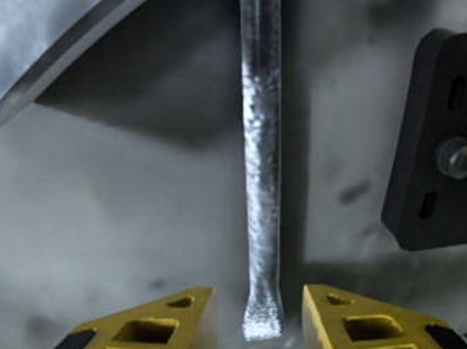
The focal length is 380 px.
**Question:** how far do I still have to push forward to be even with the grey steel chisel located at (263, 121)
**Answer:** 16 mm

**Question:** The grey steel chisel located at (263, 121): lateral and vertical shift needed to align the TCP?
(a) right by 0 mm; down by 44 mm (b) right by 0 mm; up by 44 mm
**Answer:** (b)

**Question:** Looking at this frame, how far are the fingertips from the spot at pixel (278, 333)?
(a) 24 mm (b) 49 mm
**Answer:** (b)

**Question:** For alignment with the spot at pixel (419, 223), would you move the gripper left or right?
(a) left (b) right
**Answer:** (b)

